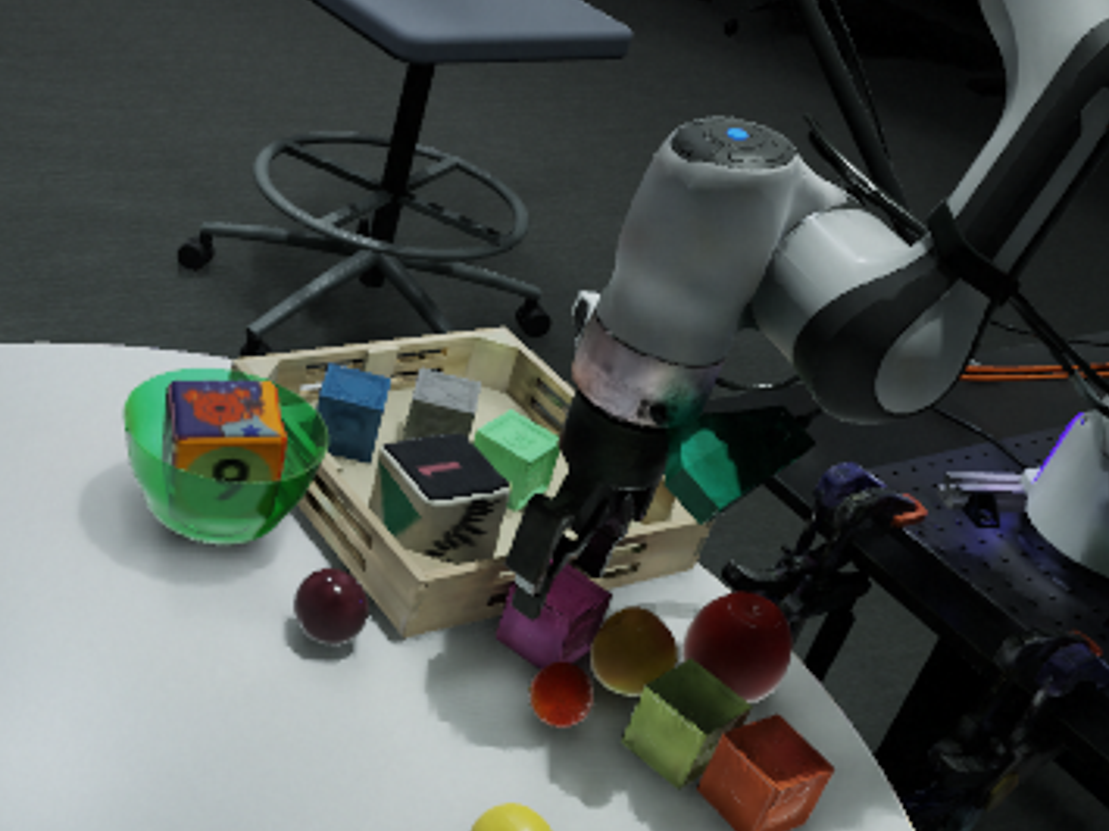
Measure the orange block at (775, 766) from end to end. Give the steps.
True span ≈ 7.5 cm
Edge pixels: (724, 818), (805, 737)
Span in pixels = sqrt((805 - 724)^2 + (818 - 737)^2) = 115 px
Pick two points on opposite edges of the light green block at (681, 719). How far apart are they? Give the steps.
True span ≈ 7.4 cm
Edge pixels: (647, 762), (716, 678)
Span in pixels = sqrt((716 - 647)^2 + (762 - 678)^2) = 109 px
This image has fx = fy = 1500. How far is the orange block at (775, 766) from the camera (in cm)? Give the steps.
Depth = focal length * true span / span in pixels = 1500 * 7.5 / 115 = 97.8 cm
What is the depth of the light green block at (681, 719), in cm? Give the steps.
Depth = focal length * true span / span in pixels = 1500 * 7.4 / 109 = 101.8 cm
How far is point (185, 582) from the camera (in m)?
1.079
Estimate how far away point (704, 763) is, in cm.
102.0
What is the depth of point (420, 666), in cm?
105.5
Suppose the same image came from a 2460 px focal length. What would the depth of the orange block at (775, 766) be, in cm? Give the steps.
Depth = focal length * true span / span in pixels = 2460 * 7.5 / 115 = 160.4 cm
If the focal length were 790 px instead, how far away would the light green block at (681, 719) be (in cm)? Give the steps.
Depth = focal length * true span / span in pixels = 790 * 7.4 / 109 = 53.6 cm
